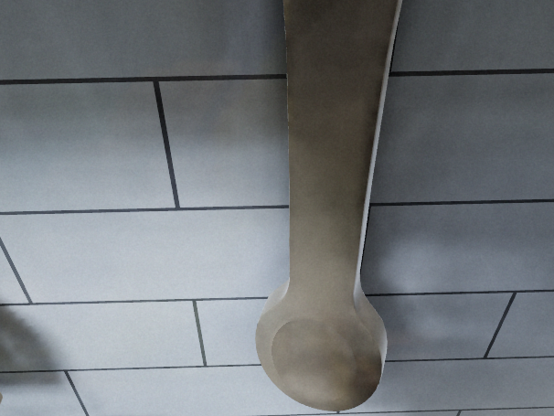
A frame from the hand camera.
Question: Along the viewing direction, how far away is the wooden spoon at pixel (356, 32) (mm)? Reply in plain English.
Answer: The camera is separated from the wooden spoon at pixel (356, 32) by 81 mm.

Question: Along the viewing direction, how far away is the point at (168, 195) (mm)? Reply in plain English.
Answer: The camera is separated from the point at (168, 195) by 134 mm.

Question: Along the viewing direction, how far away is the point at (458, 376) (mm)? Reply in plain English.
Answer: The camera is separated from the point at (458, 376) by 196 mm.

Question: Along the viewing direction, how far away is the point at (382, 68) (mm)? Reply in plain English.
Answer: The camera is separated from the point at (382, 68) by 84 mm.

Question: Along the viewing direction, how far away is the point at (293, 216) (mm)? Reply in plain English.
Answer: The camera is separated from the point at (293, 216) by 110 mm.

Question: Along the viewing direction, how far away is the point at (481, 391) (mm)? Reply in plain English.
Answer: The camera is separated from the point at (481, 391) by 204 mm.

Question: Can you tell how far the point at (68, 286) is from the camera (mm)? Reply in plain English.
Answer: The depth at the point at (68, 286) is 156 mm.

